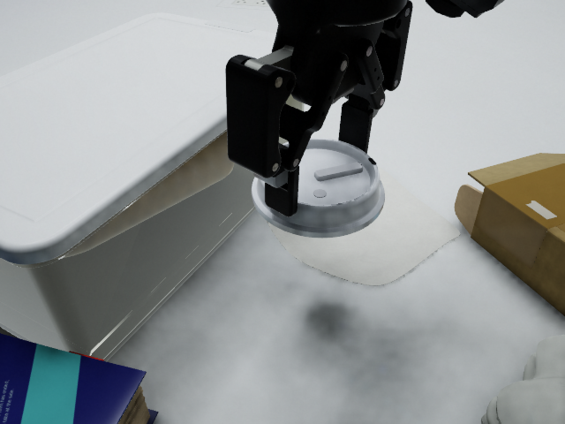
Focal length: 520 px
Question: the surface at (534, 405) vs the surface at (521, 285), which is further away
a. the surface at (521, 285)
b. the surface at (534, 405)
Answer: a

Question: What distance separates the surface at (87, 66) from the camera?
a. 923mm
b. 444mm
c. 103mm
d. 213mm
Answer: b

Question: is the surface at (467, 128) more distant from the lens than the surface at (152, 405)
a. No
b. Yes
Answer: b

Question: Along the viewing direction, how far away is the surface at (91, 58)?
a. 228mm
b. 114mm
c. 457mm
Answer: c

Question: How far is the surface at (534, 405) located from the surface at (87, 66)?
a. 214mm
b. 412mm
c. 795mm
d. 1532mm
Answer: b

